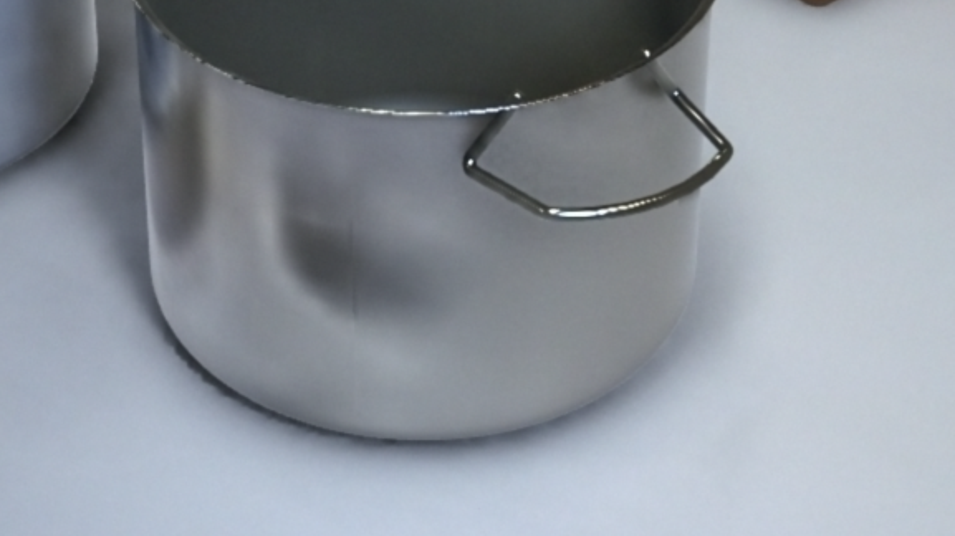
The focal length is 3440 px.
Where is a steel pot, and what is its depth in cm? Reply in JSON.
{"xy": [315, 42], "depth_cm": 59.2}
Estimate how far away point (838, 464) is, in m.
0.541
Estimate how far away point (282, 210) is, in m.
0.514
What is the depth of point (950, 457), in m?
0.543
